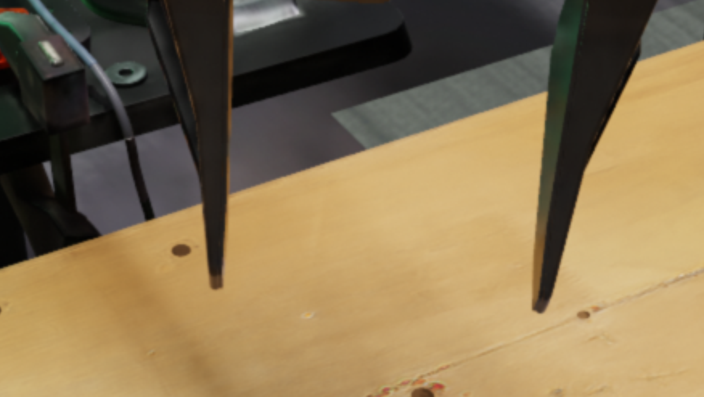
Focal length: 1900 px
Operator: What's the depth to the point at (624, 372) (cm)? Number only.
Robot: 70.5
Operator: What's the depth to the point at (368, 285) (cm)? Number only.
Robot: 75.0
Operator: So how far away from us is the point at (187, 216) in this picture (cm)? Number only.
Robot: 79.0
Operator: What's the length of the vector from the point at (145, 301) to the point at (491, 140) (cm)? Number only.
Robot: 18.0
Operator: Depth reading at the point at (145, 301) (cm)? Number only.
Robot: 74.4
